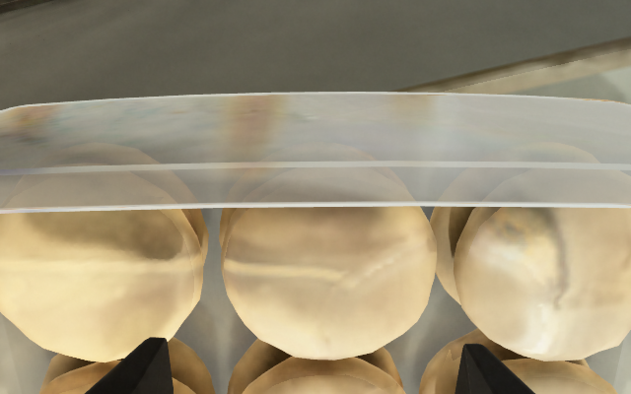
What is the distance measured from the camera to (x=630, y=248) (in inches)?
4.93

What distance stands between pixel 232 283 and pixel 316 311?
1.8cm

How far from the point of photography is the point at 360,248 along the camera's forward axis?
4.90 inches

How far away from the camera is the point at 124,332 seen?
133 mm

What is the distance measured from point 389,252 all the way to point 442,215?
2.2 centimetres

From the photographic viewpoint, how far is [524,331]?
5.24 inches

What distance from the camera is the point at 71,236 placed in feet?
0.405

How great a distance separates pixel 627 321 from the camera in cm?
13.3

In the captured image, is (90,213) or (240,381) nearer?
(90,213)

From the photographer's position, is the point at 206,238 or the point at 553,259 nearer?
the point at 553,259

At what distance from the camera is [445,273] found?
0.146 metres

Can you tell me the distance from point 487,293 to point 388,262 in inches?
0.82

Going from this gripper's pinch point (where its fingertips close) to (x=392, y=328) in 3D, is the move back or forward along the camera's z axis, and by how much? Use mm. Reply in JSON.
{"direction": "forward", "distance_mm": 24}

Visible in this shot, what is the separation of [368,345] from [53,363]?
7.8cm

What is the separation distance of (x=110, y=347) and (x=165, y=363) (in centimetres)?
3.5

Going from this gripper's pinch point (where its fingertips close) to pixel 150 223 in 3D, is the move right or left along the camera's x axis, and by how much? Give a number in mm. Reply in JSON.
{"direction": "left", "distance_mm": 31}

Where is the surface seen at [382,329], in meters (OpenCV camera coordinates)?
(0.013, 0.027, 0.133)

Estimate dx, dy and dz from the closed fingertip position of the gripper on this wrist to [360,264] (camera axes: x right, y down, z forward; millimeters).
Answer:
(9, -16, 17)

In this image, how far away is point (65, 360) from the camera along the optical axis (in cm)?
15.6

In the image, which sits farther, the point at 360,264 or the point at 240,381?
the point at 240,381

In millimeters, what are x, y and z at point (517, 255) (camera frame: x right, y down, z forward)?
(38, 11, 126)

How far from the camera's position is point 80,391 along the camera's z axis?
0.143 m

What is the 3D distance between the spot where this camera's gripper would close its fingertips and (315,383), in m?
0.034

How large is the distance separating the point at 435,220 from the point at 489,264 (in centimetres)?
2.0

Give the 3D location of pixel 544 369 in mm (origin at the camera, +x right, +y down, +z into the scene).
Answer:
(50, 37, 144)
